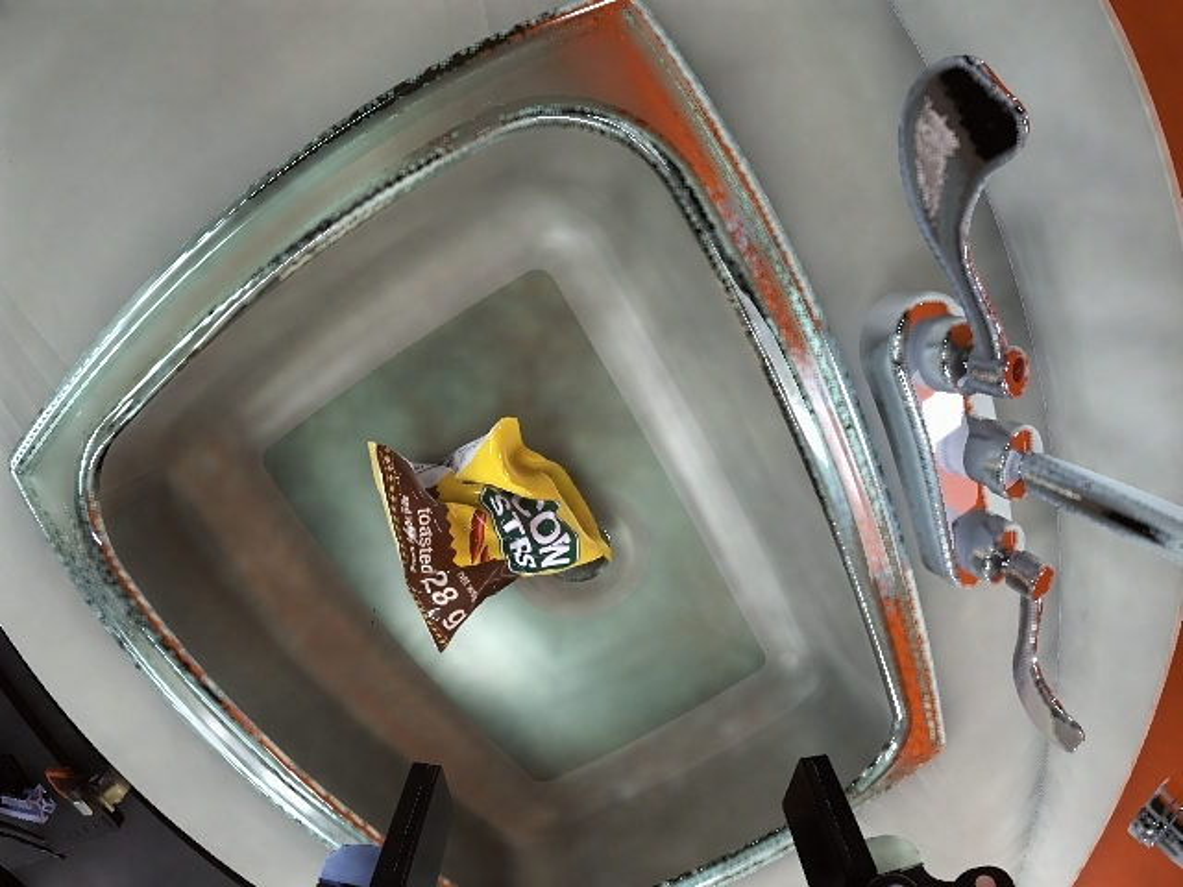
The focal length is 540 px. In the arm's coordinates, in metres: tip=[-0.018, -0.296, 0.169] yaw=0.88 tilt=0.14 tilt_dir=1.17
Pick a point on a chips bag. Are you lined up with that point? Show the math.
Chips bag: at (511, 529)
Going straight down, the gripper lands at: (563, 533)
Error right in the image ~ -0.026 m
Error up in the image ~ 0.005 m
Image right, in the arm's axes = (cos(yaw), sin(yaw)) = (cos(0.88), sin(0.88)) = (0.637, 0.771)
Image up, in the arm's axes = (-sin(yaw), cos(yaw)) = (-0.771, 0.637)
Move = error right * image right + error up * image up = -0.026 * (0.637, 0.771) + 0.005 * (-0.771, 0.637) = (-0.020, -0.017) m
Target = tip + move = (-0.018, -0.296) + (-0.020, -0.017) = (-0.038, -0.313) m
Distance to move = sqrt((-0.020)**2 + (-0.017)**2) = 0.026 m
Lined up (within 0.02 m)? 0.026 >= 0.02, so no
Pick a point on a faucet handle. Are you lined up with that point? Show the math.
Faucet handle: at (936, 111)
Going straight down, the gripper lands at: (563, 533)
Error right in the image ~ 0.081 m
Error up in the image ~ 0.164 m
Image right, in the arm's axes = (cos(yaw), sin(yaw)) = (cos(0.88), sin(0.88)) = (0.637, 0.771)
Image up, in the arm's axes = (-sin(yaw), cos(yaw)) = (-0.771, 0.637)
Move = error right * image right + error up * image up = 0.081 * (0.637, 0.771) + 0.164 * (-0.771, 0.637) = (-0.075, 0.167) m
Target = tip + move = (-0.018, -0.296) + (-0.075, 0.167) = (-0.093, -0.129) m
Distance to move = sqrt((-0.075)**2 + 0.167**2) = 0.183 m
Lined up (within 0.02 m)? 0.183 >= 0.02, so no
